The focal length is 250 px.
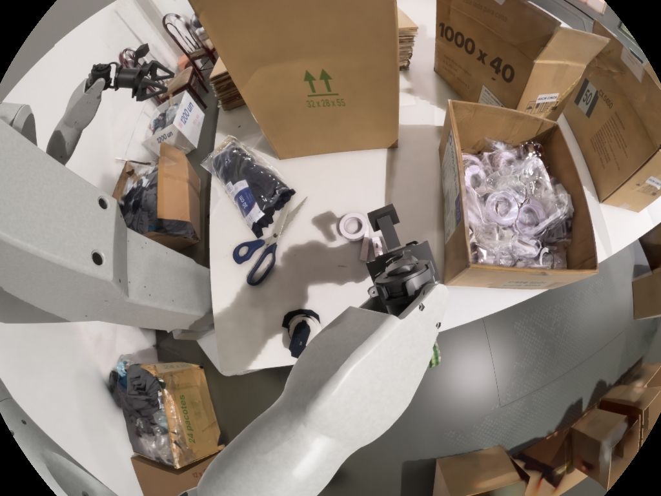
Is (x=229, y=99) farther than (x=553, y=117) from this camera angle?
Yes

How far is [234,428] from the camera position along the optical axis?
4.240 ft

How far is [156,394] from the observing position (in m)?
1.034

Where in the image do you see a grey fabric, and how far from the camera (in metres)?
(142, 414), 0.994 metres

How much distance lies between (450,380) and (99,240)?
60.88 inches

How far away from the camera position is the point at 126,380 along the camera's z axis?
3.520 feet

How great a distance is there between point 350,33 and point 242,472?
1.945 feet

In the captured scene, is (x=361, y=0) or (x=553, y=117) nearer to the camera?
(x=361, y=0)

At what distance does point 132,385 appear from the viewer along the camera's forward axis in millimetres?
1016

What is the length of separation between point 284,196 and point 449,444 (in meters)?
1.524

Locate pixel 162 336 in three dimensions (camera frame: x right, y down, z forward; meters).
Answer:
(-1.314, 0.691, 1.613)

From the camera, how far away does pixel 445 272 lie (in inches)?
18.70

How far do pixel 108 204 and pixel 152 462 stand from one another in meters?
1.656

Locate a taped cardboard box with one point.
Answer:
[186,406]

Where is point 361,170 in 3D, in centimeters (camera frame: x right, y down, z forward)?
(7.6, -19.4, 61.1)

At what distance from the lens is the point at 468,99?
0.589 m

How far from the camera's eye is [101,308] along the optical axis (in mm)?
362

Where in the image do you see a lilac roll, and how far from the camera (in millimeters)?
[488,211], 415 millimeters

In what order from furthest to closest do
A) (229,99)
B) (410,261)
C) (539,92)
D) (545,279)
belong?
(229,99), (539,92), (545,279), (410,261)

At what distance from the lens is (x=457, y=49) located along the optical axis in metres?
0.505
